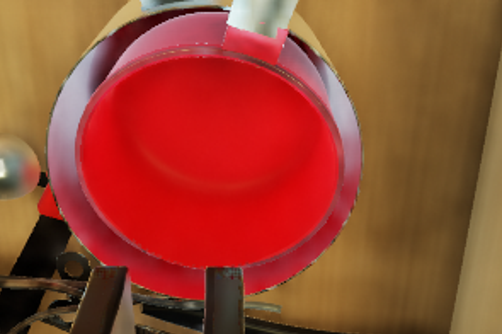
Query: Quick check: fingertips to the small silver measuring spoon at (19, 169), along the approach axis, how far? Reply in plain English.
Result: About 103 millimeters, forward only.
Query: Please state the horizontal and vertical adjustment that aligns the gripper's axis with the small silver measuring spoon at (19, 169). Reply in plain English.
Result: The alignment correction needed for the small silver measuring spoon at (19, 169) in gripper coordinates is 55 millimeters left and 14 millimeters down.
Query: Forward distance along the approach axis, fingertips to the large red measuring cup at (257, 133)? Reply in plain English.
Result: 100 millimeters or so.
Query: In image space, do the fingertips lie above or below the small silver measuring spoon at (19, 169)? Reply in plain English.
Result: The fingertips appear below the small silver measuring spoon at (19, 169) in the image.
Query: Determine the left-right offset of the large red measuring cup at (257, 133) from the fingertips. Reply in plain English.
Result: For the large red measuring cup at (257, 133): 19 millimeters right.
